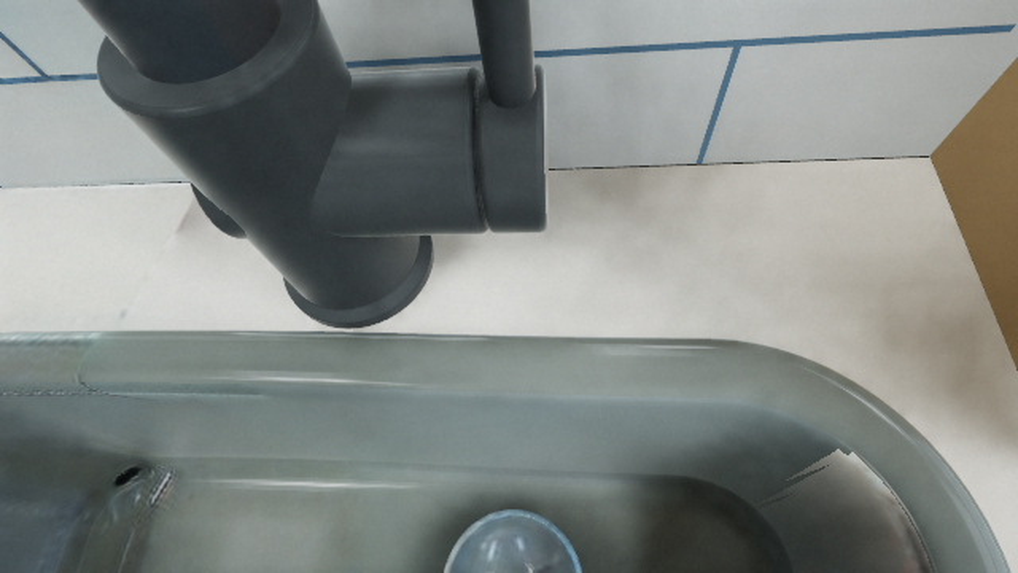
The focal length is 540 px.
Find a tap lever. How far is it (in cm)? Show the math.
Pixel: (524, 152)
Edges: (475, 117), (547, 115)
Span in pixels = sqrt((547 - 475)**2 + (117 - 115)**2) = 72 px
Real span ~ 1.1 cm
Depth = focal length * real span / span in pixels = 540 * 1.1 / 72 = 8.2 cm
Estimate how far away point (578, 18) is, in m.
0.103
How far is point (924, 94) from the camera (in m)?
0.116
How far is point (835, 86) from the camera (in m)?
0.115
